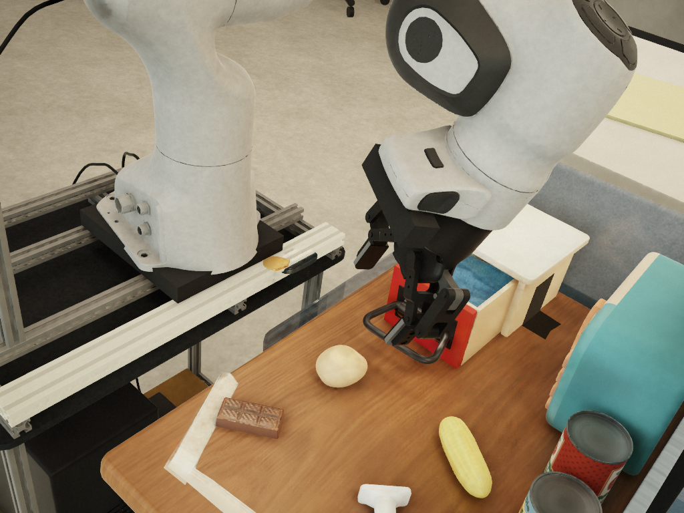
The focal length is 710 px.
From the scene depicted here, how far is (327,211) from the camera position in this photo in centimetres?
227.0

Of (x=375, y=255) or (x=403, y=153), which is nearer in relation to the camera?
(x=403, y=153)

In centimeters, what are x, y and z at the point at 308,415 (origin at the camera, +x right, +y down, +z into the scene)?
(-3.5, 16.6, 73.9)

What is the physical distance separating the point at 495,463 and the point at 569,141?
36.0 centimetres

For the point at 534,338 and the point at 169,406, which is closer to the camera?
the point at 534,338

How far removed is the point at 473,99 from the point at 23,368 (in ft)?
1.854

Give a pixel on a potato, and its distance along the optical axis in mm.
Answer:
[336,370], 750 mm

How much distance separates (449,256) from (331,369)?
0.216 meters

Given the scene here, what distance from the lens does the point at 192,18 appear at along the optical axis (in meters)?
0.663

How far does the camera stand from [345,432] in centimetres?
72.7

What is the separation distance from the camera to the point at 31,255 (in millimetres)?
870

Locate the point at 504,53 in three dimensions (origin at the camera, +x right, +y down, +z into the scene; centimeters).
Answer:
(11.4, -14.2, 49.6)

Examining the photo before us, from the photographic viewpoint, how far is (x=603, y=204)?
945 mm

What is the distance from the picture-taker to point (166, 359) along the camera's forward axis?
0.819 metres

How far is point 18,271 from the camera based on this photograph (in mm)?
867

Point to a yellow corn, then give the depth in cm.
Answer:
(480, 483), 66.5 cm

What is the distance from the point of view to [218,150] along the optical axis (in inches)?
30.34

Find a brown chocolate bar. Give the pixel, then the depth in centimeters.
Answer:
(258,423), 70.7 centimeters

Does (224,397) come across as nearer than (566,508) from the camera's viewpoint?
No

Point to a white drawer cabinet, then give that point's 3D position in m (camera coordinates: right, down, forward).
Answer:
(535, 248), at (0.236, -0.009, 0.863)

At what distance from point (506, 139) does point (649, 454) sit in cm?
37.1
